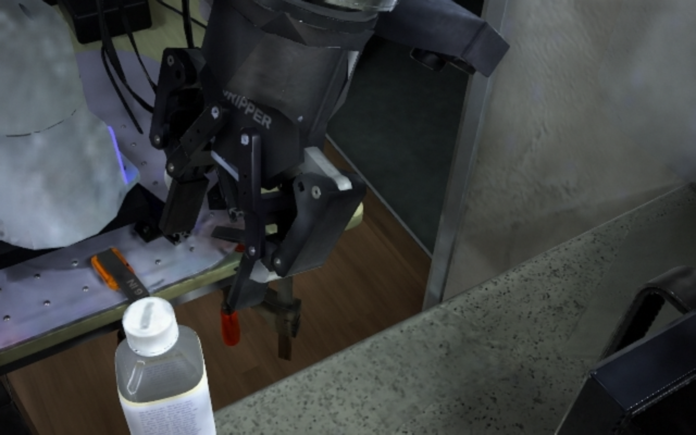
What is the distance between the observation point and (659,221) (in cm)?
83.7

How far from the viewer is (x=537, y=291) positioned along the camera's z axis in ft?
2.470

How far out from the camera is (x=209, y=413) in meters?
0.500

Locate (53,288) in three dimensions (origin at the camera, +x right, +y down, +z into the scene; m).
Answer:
(-0.311, 0.075, 0.765)

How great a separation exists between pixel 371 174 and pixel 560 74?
1138mm

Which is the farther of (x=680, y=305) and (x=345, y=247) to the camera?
(x=345, y=247)

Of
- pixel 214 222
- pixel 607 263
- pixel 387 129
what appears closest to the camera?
pixel 607 263

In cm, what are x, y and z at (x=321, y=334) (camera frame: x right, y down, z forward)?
(-6.4, 28.1, 173.8)

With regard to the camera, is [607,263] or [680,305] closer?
[680,305]

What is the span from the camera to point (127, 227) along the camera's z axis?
83.0cm

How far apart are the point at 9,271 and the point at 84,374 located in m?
0.926

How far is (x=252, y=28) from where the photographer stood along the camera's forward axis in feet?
1.027

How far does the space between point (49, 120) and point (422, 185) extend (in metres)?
1.535

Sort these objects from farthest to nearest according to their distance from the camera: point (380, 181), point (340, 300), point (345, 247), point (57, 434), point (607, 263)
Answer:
point (380, 181), point (345, 247), point (340, 300), point (57, 434), point (607, 263)

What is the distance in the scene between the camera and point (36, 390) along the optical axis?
1591 mm

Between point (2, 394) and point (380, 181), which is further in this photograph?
point (380, 181)

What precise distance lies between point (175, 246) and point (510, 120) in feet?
1.980

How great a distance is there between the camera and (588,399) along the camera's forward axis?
1.198ft

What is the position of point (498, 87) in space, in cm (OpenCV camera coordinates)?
(24.2, -20.8, 116.1)

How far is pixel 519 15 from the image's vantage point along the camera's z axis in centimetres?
106.2

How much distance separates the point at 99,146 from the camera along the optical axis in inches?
29.30

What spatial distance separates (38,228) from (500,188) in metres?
0.777

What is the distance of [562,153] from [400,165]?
110.5 centimetres
